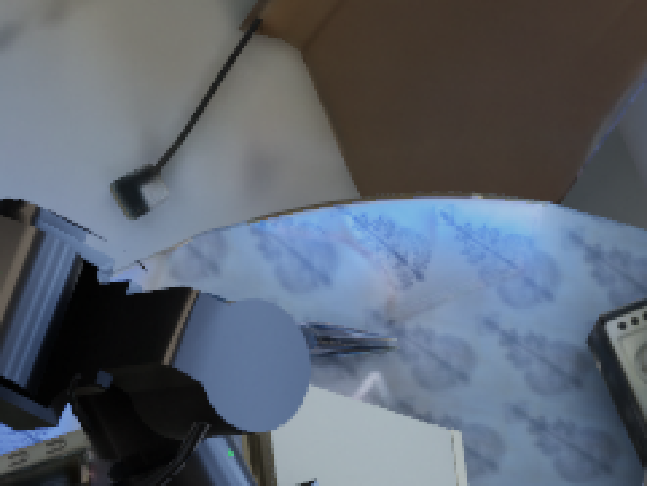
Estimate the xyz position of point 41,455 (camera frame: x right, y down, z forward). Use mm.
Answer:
(-136, 102, 1667)

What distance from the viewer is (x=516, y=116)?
2.510 metres

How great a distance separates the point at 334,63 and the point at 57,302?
1251mm

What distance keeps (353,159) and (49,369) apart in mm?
1234

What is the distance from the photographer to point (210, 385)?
1435 millimetres

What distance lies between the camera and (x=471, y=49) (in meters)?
2.544

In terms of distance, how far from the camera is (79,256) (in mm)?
1493

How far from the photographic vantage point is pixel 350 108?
270.6 cm

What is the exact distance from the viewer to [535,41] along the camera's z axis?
2.472m

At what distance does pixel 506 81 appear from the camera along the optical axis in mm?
2513

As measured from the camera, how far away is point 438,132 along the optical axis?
2602mm

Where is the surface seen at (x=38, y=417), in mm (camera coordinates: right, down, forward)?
(-122, 75, 1479)

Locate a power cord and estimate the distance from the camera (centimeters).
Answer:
[130, 200], 268.7 centimeters

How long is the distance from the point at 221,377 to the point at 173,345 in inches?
1.03

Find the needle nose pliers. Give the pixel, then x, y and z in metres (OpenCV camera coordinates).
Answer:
(318, 328), at (-0.003, 0.049, 1.973)
